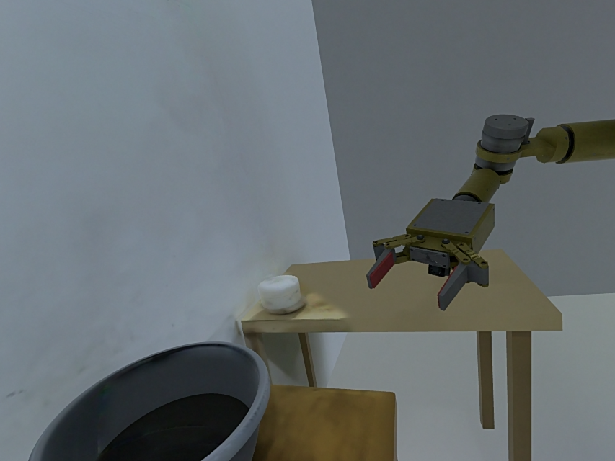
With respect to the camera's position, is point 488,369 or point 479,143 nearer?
point 479,143

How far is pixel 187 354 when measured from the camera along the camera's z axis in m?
0.616

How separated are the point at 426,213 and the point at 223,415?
45.5cm

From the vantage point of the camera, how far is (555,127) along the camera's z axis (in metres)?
0.578

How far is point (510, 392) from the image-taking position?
88.8cm

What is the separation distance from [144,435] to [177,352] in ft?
0.436

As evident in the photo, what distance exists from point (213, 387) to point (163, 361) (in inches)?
4.00

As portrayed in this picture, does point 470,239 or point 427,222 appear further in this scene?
point 427,222

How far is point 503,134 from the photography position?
1.807 feet

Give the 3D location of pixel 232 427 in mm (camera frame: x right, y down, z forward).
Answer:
(-115, 303, 520)

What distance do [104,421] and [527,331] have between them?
89.5cm

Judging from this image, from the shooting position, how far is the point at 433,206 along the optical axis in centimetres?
53.6

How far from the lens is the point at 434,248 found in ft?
1.506

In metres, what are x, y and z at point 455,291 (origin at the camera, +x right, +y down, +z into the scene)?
(0.173, 0.072, 0.406)

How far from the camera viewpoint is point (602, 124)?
0.568 meters

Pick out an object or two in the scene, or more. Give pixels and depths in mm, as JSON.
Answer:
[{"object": "white round container", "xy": [270, 296], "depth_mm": 1026}]

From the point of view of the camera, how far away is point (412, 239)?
1.585 ft

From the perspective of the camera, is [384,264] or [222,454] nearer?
[222,454]
